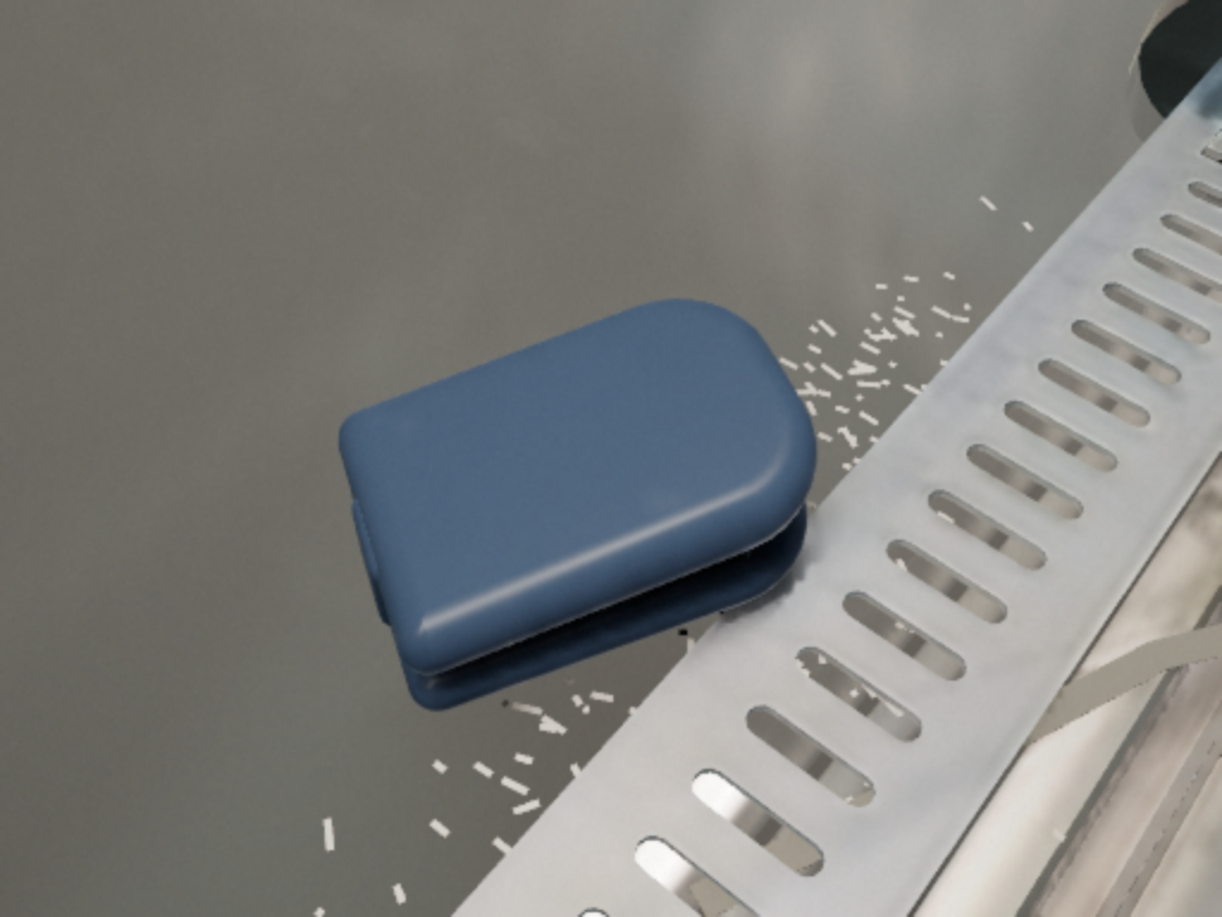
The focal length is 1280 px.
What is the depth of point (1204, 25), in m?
0.340
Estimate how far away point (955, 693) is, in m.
0.165
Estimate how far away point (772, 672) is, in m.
0.166
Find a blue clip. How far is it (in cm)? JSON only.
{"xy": [643, 433], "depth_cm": 16.5}
